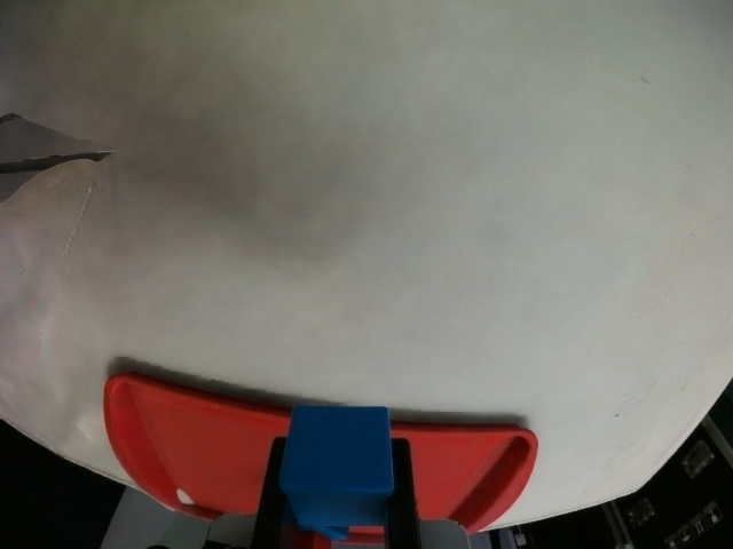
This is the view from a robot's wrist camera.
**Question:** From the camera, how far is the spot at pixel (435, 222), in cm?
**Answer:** 16.3

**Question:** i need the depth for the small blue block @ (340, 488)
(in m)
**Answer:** 0.071

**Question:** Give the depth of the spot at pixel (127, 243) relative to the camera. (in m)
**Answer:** 0.164

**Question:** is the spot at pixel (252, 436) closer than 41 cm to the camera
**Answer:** Yes

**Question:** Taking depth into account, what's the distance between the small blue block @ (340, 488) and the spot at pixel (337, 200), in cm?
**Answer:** 12.4

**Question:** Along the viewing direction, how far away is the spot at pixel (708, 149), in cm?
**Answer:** 13.4

